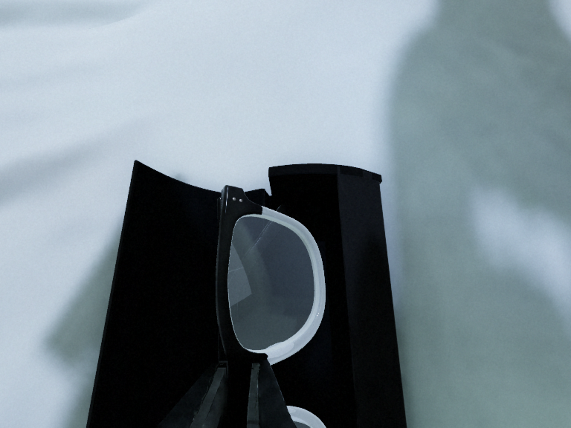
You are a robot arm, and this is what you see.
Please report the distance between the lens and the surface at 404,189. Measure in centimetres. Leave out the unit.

13.4

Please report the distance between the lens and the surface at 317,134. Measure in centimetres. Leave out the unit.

14.1

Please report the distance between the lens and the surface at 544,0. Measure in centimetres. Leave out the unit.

17.3

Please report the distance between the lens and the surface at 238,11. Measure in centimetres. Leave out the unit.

16.4

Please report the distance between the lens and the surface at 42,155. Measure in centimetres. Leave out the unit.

12.0

